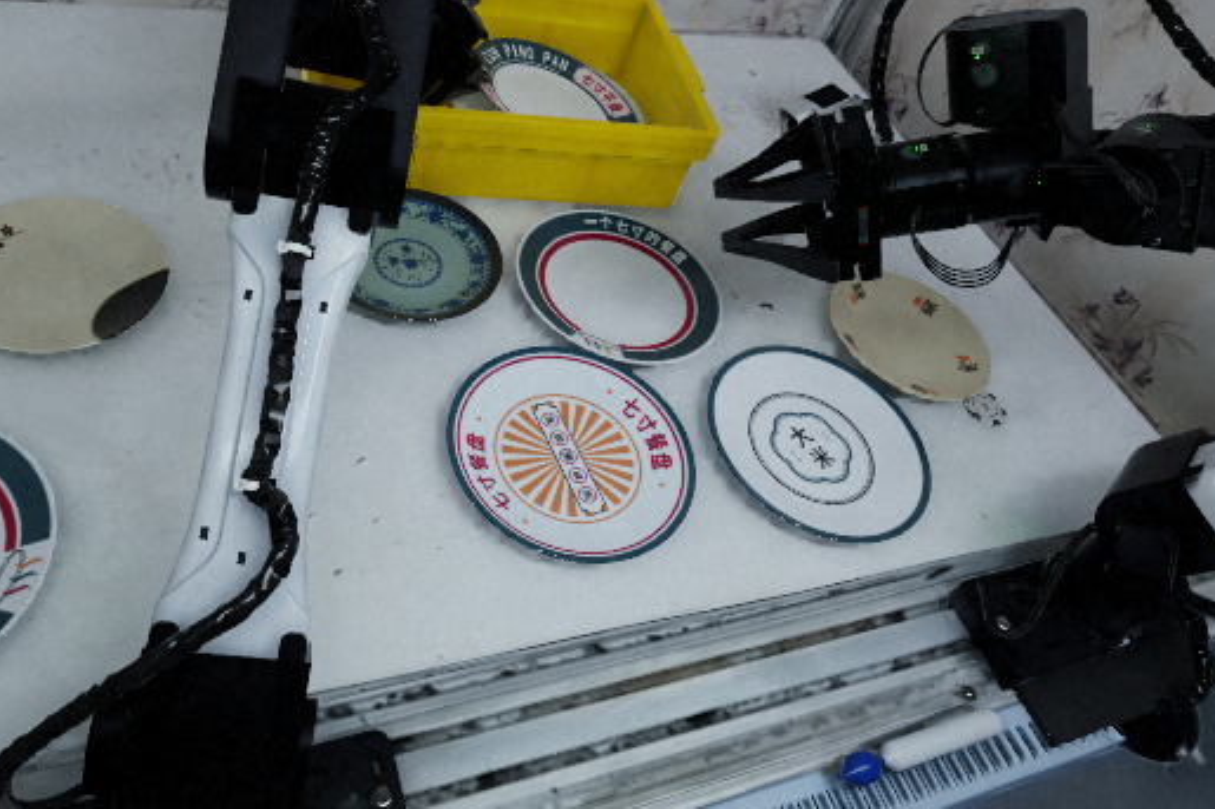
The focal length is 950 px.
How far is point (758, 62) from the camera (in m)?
1.166
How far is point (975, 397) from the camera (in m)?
0.833
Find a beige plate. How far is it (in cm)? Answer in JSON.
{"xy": [867, 314], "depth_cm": 87.3}
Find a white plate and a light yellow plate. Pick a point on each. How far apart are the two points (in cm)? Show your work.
White plate: at (824, 479), depth ≈ 72.6 cm
Light yellow plate: at (90, 255), depth ≈ 71.0 cm
Gap in the image plane ≈ 58.0 cm
Depth gap = 72.6 - 71.0 = 1.6 cm
Total distance = sqrt(gap in the image plane^2 + depth gap^2) = sqrt(58.0^2 + 1.6^2) = 58.0 cm
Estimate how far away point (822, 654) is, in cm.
63.0
